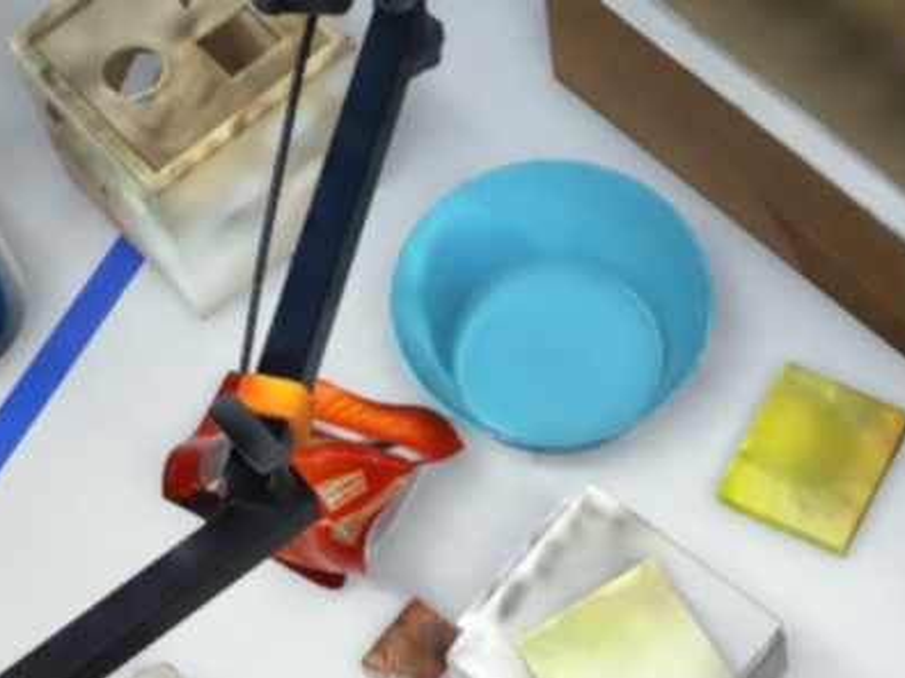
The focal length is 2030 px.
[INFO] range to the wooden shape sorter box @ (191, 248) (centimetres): 113.8
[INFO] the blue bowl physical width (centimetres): 17.7
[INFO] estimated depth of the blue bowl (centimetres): 118.9
